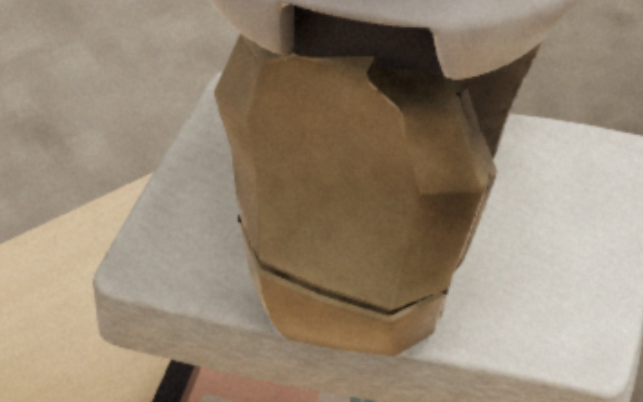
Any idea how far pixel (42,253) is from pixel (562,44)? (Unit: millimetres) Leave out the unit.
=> 702
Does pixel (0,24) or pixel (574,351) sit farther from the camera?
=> pixel (0,24)
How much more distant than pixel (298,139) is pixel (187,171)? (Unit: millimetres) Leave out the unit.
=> 82
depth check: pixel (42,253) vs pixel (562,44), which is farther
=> pixel (562,44)
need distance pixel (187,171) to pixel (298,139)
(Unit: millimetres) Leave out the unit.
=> 86
